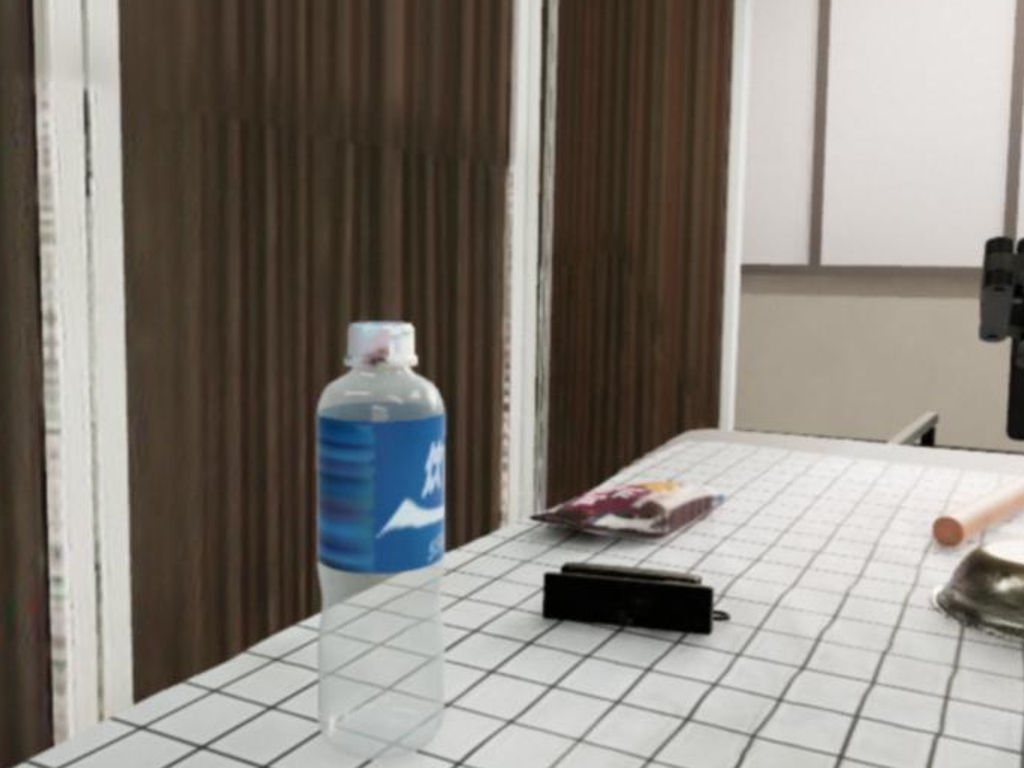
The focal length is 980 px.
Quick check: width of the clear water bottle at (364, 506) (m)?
0.060
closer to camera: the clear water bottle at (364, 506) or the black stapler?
clear water bottle
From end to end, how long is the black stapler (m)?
0.109
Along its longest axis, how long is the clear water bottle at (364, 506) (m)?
0.180
